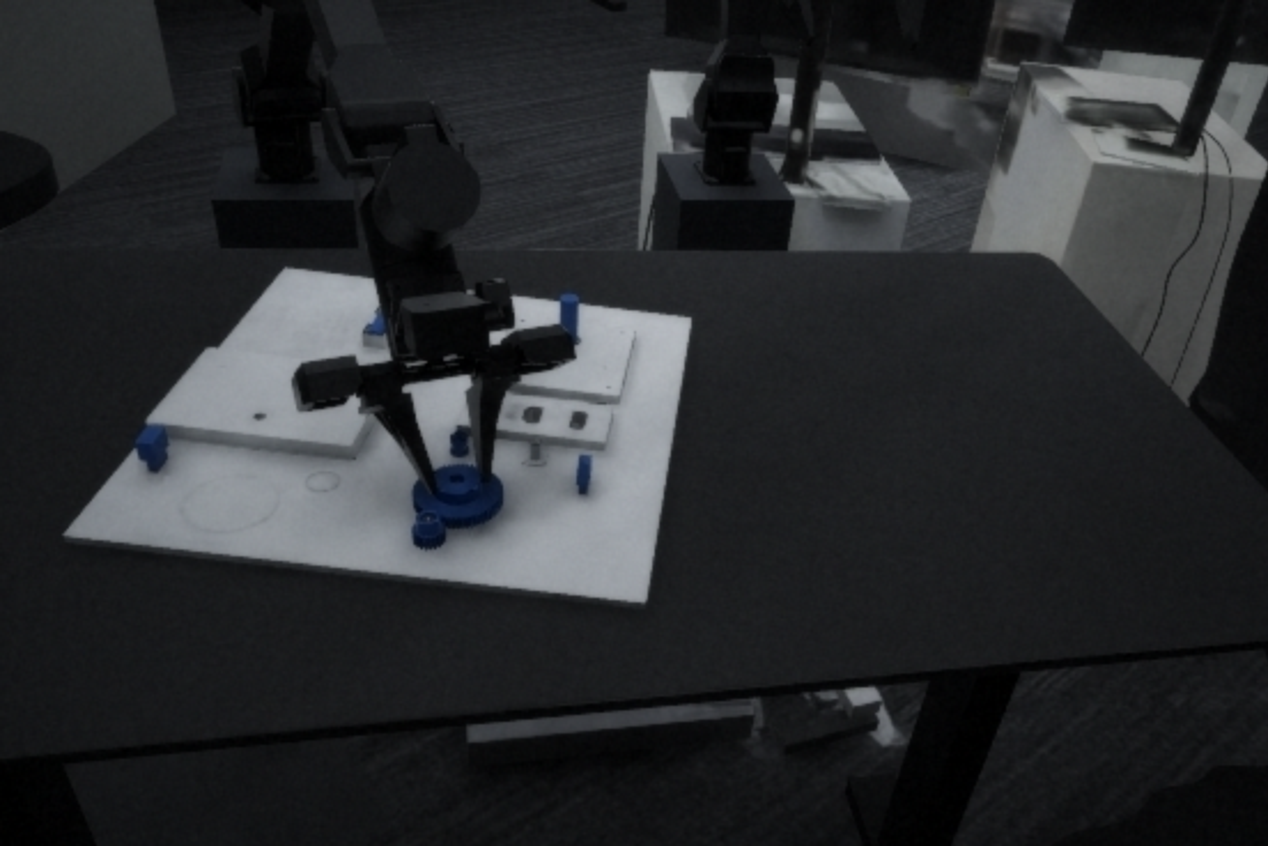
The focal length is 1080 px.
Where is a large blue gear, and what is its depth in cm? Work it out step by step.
Location: (478, 497)
Edge pixels: (413, 496), (503, 496)
Apparent span = 503 - 413 = 90 px
Physical span ≈ 6.1 cm
Distance from the camera = focal length × physical span / apparent span = 1080 × 6.1 / 90 = 73.2 cm
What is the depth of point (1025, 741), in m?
1.63
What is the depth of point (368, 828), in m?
1.40
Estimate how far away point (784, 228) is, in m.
1.31
